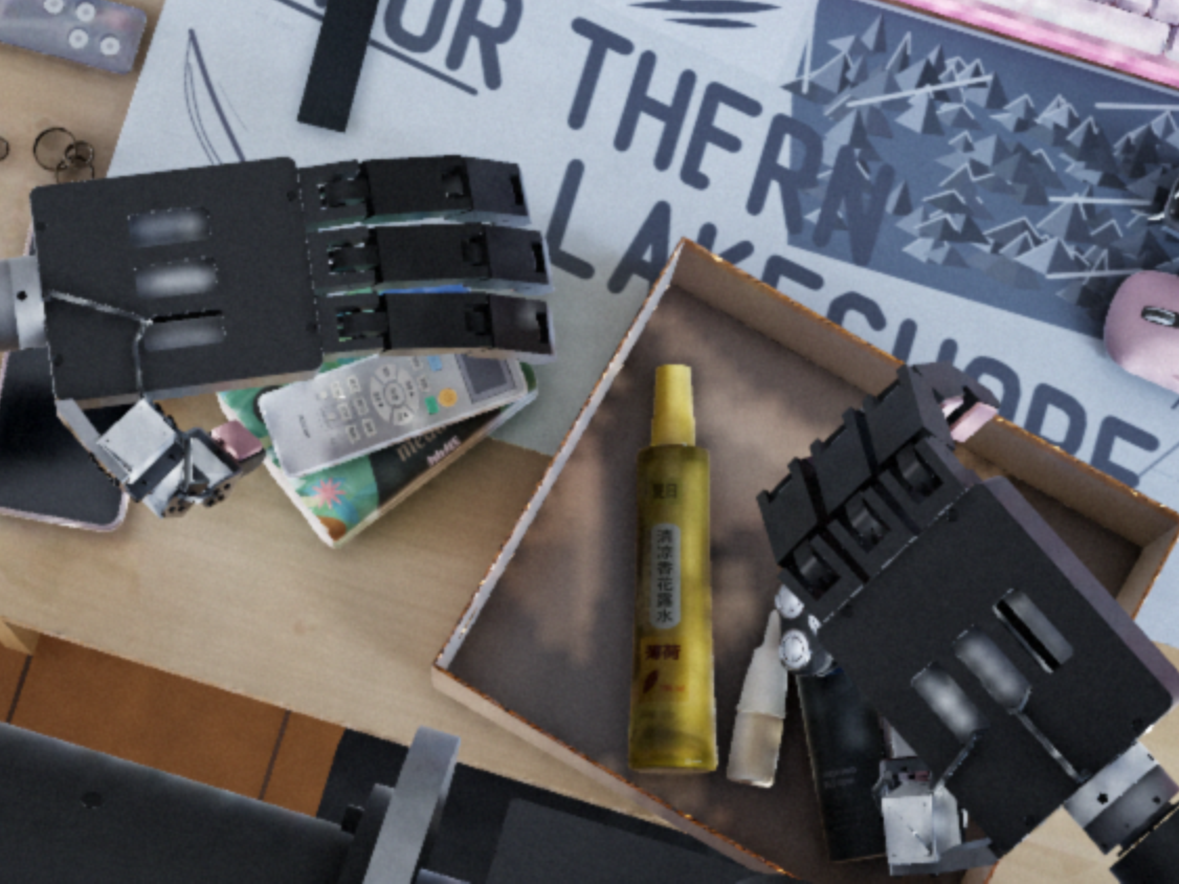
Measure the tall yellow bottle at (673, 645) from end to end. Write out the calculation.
Real size ≈ 17.4 cm
Edges: (673, 444), (673, 774)
Apparent size = 774 − 444 = 330 px
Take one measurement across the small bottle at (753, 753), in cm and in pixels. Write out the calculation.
Real size ≈ 3.7 cm
Edges: (749, 783), (761, 712)
Apparent size = √((761 − 749)² + (783 − 712)²) = 72 px
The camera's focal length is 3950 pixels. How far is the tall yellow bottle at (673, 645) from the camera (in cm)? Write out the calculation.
Depth = focal length × real size ÷ apparent size = 3950 × 17.4 ÷ 330 = 208.3 cm
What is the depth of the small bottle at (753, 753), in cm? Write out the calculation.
Depth = focal length × real size ÷ apparent size = 3950 × 3.7 ÷ 72 = 203.0 cm
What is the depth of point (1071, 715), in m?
1.742
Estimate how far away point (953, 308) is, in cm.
213.5
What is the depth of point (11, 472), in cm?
210.0
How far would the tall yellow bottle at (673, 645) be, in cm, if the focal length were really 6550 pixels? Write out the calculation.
Depth = focal length × real size ÷ apparent size = 6550 × 17.4 ÷ 330 = 345.4 cm
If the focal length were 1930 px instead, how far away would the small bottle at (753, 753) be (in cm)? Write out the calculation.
Depth = focal length × real size ÷ apparent size = 1930 × 3.7 ÷ 72 = 99.2 cm
